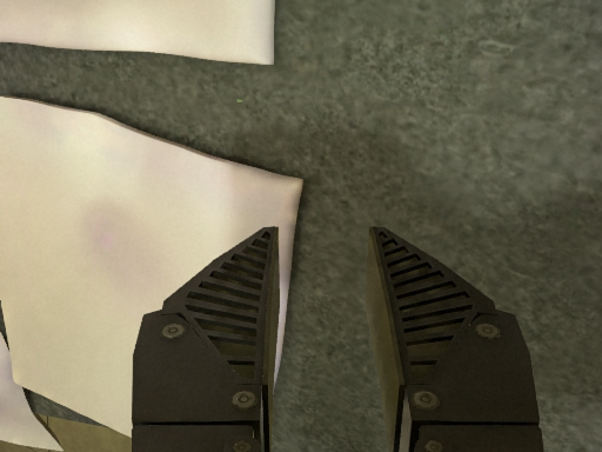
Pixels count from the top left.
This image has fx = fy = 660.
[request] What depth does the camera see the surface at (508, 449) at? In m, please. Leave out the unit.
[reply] 0.117
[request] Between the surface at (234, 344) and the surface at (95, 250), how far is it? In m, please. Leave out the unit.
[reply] 0.338
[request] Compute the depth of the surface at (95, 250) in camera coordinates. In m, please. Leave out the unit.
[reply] 0.458
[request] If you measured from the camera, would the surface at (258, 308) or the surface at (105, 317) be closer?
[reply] surface at (258, 308)
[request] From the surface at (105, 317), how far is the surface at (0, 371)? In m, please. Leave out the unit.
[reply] 0.164
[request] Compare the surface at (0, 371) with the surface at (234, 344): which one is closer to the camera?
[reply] surface at (234, 344)
